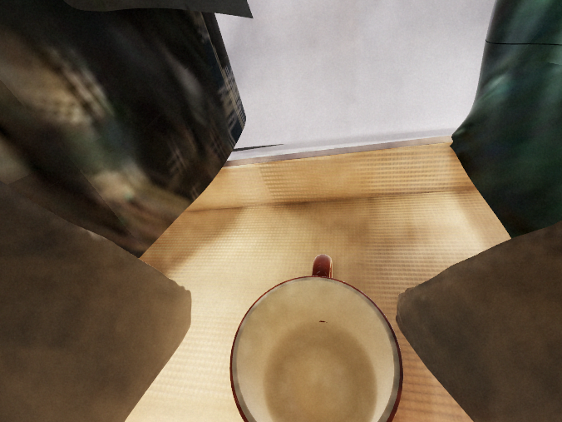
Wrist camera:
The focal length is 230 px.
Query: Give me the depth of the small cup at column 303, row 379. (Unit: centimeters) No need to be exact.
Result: Approx. 11 centimeters
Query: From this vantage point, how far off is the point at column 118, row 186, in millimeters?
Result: Approx. 144 millimeters
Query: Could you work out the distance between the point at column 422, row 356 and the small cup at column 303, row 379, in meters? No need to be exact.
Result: Approx. 0.07 meters
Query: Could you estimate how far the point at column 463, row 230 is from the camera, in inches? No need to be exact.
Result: Approx. 7 inches
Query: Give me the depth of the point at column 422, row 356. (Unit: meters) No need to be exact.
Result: Approx. 0.06 meters
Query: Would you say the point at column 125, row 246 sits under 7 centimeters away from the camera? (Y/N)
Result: N
